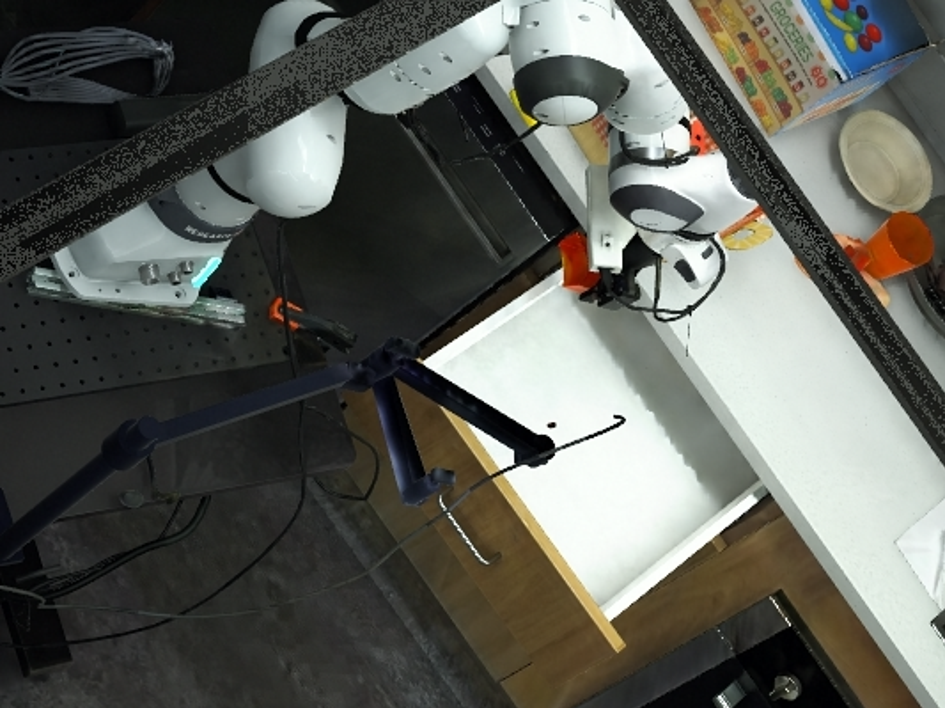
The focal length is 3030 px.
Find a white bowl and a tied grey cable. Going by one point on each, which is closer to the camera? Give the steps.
White bowl: at (906, 185), depth ≈ 417.1 cm
Tied grey cable: at (137, 48), depth ≈ 367.2 cm
Comparison: 367.2 < 417.1
Closer: tied grey cable
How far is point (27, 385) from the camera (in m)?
3.42
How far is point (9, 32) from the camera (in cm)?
360.5
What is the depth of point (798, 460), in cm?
388.3
